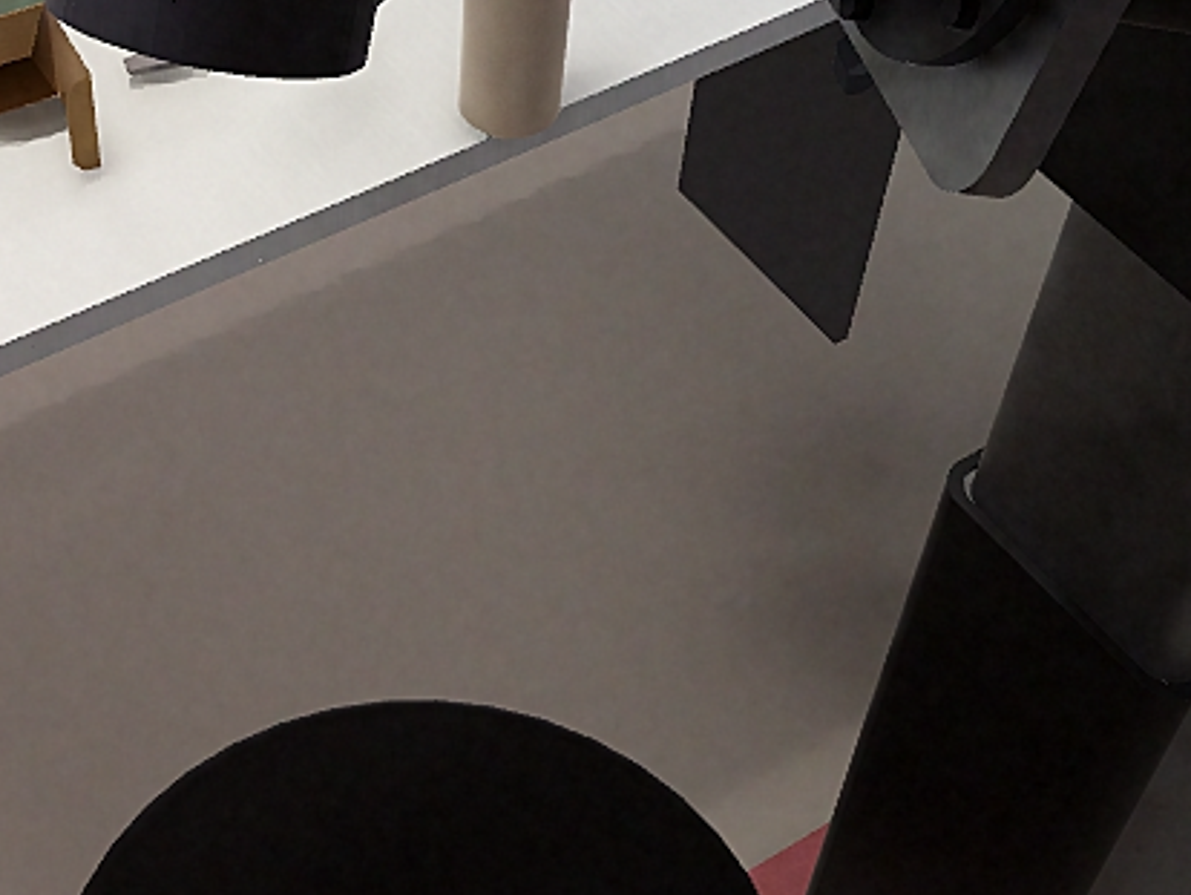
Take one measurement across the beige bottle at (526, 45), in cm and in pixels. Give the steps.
Physical span ~ 5.6 cm
Endpoints: (460, 42), (566, 48)
Span in the image = sqrt((566 - 460)**2 + (48 - 42)**2) = 106 px
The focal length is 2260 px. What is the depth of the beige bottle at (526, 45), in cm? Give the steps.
Depth = focal length * physical span / span in the image = 2260 * 5.6 / 106 = 119.4 cm
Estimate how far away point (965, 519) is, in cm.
105.1
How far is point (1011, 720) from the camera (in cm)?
109.4
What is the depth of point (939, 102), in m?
0.63
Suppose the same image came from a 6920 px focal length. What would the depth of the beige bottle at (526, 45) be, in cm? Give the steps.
Depth = focal length * physical span / span in the image = 6920 * 5.6 / 106 = 365.6 cm
